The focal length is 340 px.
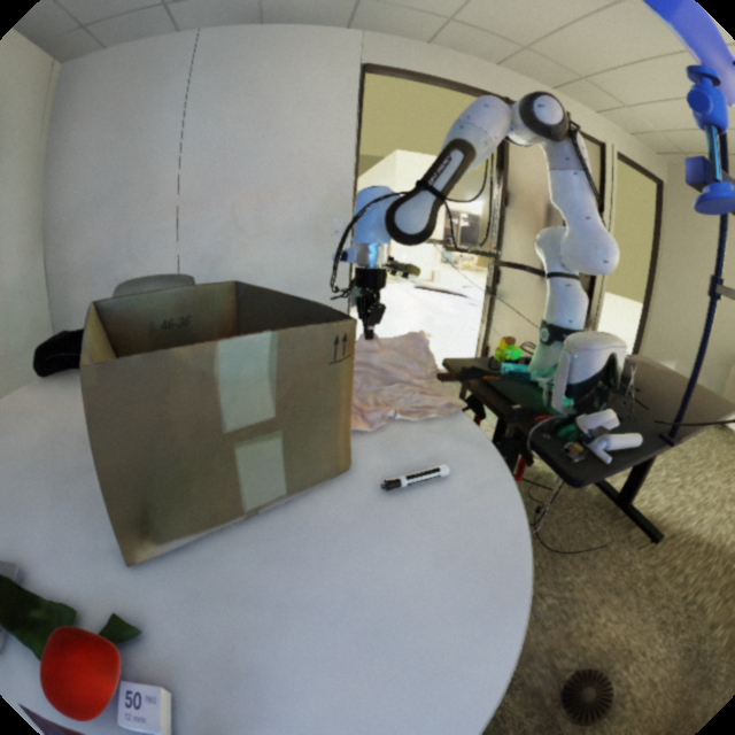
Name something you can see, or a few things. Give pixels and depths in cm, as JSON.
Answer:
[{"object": "pink towel", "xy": [408, 373], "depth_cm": 84.8}, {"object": "white rounded casing", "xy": [573, 384], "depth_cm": 57.5}, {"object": "brown cardboard box", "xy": [195, 447], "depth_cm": 34.7}, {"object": "red rounded blob", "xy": [102, 645], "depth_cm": 16.6}, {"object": "small white box", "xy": [161, 691], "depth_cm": 16.3}, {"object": "white gadget", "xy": [600, 431], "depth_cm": 56.3}]

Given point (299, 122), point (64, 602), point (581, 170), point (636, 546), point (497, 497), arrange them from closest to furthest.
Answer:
point (64, 602)
point (497, 497)
point (581, 170)
point (636, 546)
point (299, 122)

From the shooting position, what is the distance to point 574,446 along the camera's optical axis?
1.864 ft

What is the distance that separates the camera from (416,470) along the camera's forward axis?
22.11 inches

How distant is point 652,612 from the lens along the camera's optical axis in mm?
725

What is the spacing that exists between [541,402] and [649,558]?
3.813ft

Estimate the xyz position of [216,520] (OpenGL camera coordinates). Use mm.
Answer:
(-203, -206, -394)

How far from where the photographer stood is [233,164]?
1.81 m

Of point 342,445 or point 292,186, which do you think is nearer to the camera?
point 342,445

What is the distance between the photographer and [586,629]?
755mm

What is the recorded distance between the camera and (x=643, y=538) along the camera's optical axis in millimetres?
1093

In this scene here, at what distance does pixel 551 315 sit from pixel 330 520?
673 millimetres

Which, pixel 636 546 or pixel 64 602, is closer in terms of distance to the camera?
pixel 64 602

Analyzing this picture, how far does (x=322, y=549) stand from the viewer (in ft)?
1.29

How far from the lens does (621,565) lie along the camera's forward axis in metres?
0.98

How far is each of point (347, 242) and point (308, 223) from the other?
0.30 meters

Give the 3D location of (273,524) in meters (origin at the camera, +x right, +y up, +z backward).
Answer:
(-0.130, -0.219, -0.426)

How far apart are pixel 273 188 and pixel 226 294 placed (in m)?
1.56
